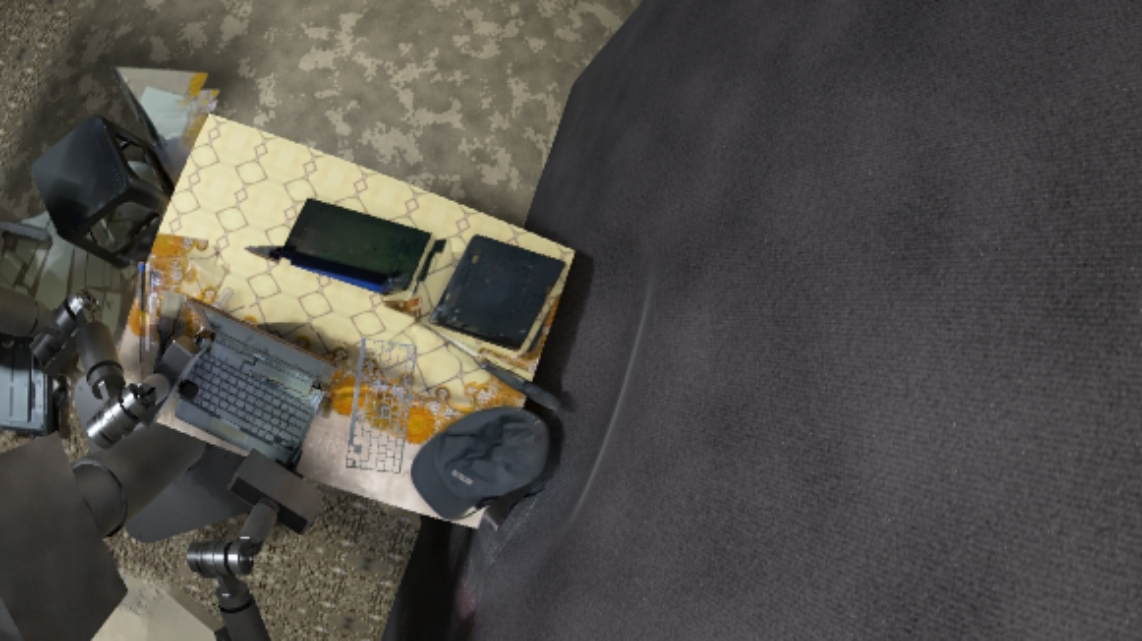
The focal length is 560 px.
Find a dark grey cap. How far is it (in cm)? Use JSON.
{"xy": [490, 449], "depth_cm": 110.2}
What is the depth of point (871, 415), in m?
0.458
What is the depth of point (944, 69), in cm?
45.8
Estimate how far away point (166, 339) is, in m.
0.966
